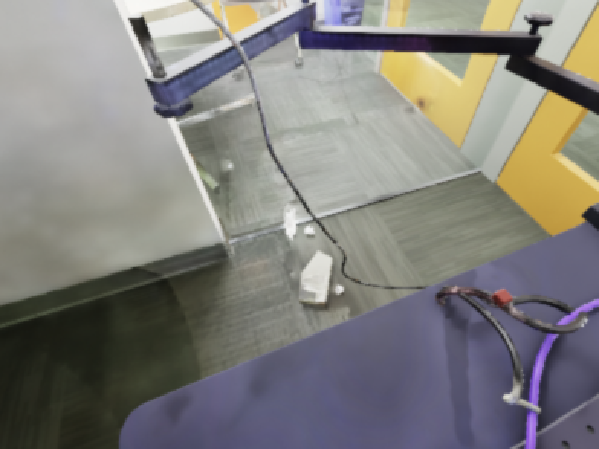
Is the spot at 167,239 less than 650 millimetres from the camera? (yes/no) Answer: no
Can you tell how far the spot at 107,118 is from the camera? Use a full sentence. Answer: From the viewpoint of this photo, the spot at 107,118 is 758 millimetres away.
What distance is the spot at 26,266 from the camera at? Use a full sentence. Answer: The spot at 26,266 has a depth from the camera of 1009 millimetres.
